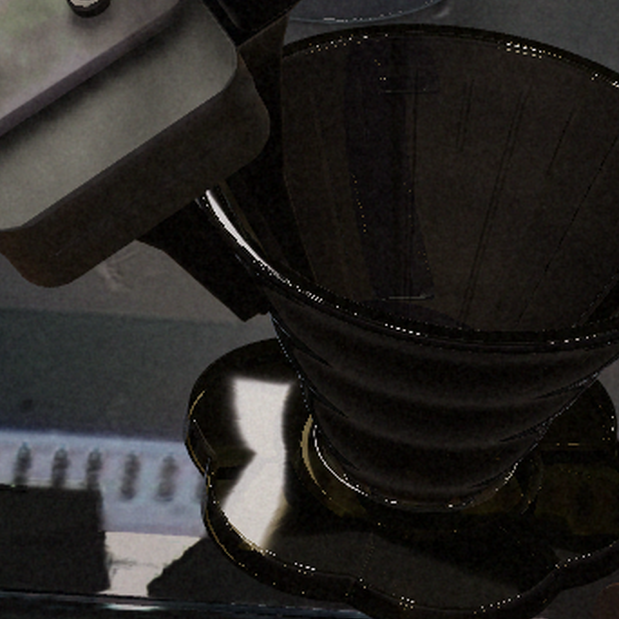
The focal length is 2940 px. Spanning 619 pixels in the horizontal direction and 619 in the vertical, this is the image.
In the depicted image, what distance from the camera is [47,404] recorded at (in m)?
0.883

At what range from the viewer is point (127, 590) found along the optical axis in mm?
819

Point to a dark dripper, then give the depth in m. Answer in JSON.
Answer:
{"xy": [393, 446], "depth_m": 0.575}

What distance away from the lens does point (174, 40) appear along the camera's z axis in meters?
0.392

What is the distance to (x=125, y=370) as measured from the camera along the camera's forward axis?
896 mm

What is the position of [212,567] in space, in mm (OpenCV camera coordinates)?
(-27, 72, 827)

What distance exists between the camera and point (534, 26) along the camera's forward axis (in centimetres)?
105.4

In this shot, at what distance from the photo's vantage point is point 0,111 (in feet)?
1.276

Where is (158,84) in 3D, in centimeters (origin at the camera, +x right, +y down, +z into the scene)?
(-2.0, -3.0, 39.0)

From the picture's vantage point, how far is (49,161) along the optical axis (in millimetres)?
389

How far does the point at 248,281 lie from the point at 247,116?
0.148 m

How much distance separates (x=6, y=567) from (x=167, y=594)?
0.046 metres

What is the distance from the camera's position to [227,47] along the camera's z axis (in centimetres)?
39.0
